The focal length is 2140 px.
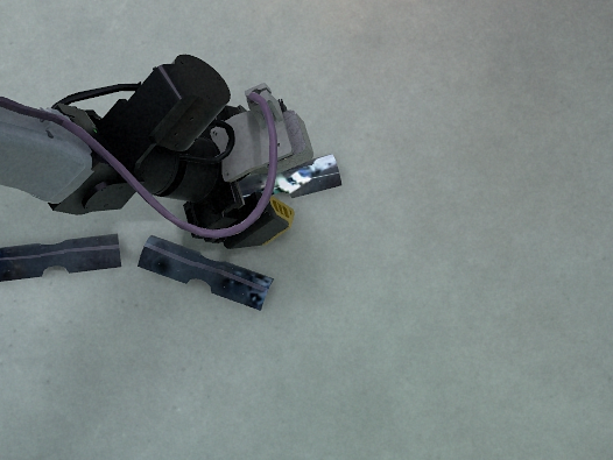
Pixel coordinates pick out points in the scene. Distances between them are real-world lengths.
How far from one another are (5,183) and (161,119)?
155mm

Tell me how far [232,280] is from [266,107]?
0.653 feet

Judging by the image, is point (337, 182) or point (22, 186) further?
point (337, 182)

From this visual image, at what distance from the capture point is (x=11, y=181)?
163.7 cm

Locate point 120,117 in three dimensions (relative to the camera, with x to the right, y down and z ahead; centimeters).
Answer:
(-15.2, -9.3, 175.1)

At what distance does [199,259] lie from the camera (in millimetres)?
1894

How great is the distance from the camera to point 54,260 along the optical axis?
189.2 centimetres

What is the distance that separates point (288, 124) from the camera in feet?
5.974

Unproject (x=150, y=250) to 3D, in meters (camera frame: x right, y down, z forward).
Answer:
(-0.138, 0.019, 1.895)

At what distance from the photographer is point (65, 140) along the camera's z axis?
1.664 m

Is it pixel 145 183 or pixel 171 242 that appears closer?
pixel 145 183

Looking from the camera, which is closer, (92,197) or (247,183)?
(92,197)

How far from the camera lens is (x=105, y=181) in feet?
5.628

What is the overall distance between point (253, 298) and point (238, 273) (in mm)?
27

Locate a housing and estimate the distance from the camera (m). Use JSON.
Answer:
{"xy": [16, 259], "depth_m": 1.891}

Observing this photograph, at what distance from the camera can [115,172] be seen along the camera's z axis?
1.718m

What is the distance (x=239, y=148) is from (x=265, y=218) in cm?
6.9

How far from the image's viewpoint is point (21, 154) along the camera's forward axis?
63.40 inches
